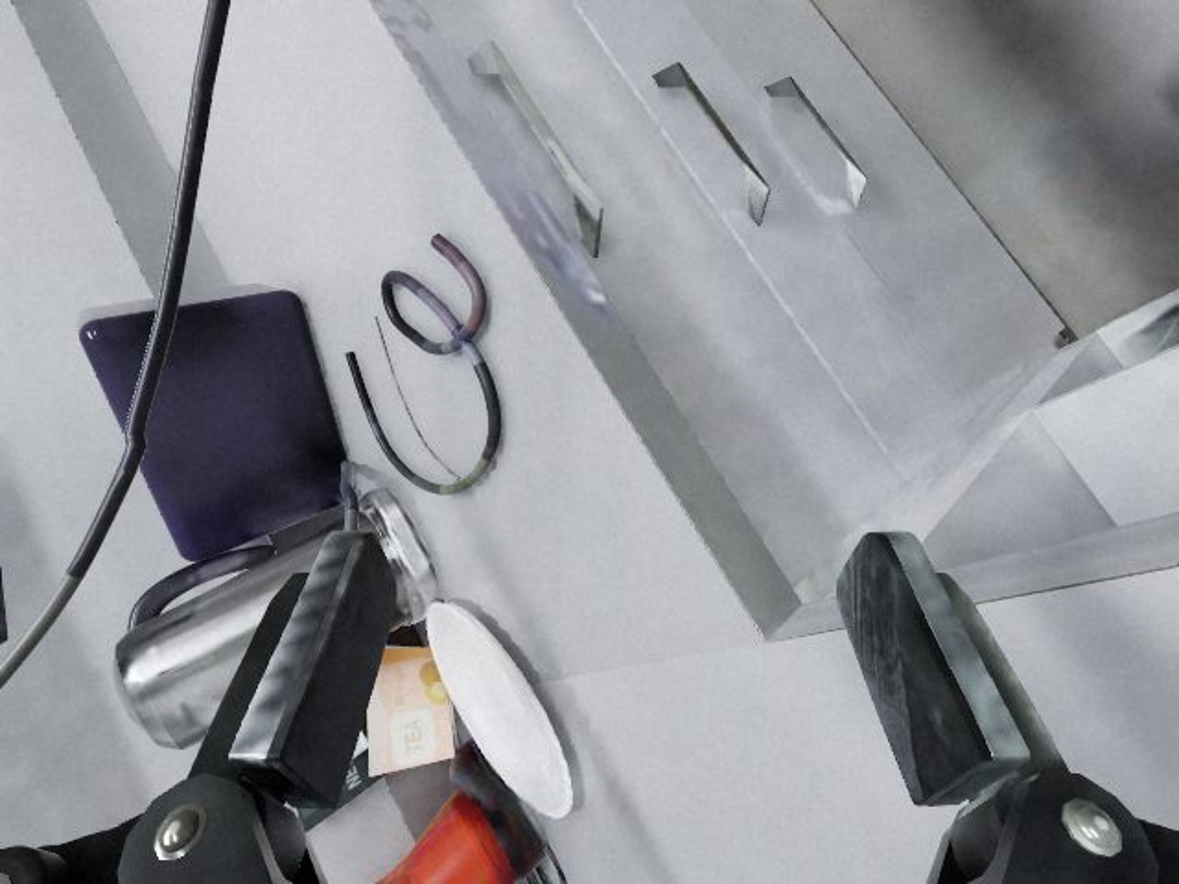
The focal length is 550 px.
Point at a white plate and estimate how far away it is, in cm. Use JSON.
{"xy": [465, 671], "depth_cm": 62.0}
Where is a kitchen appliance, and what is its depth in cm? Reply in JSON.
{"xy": [489, 787], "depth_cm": 60.2}
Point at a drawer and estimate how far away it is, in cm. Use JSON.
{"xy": [857, 140], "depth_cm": 68.7}
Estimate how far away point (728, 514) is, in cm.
28.4
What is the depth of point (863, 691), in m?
0.227
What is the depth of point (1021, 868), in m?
0.058
